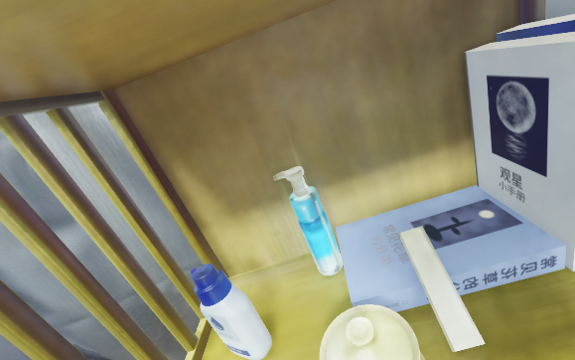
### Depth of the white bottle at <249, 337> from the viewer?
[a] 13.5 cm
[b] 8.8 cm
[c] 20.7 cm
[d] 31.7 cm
d

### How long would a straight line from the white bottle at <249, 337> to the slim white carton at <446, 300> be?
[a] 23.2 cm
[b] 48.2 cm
a

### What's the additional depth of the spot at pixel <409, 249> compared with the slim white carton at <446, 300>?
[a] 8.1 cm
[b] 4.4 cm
b

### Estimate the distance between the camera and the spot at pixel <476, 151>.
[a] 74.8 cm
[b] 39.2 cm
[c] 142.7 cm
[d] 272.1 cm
b

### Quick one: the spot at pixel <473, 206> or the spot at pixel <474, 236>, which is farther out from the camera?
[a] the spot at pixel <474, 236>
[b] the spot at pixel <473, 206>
b

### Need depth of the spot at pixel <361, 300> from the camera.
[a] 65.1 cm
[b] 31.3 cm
b

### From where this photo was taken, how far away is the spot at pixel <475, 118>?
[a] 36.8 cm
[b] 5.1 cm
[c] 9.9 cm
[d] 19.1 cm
a

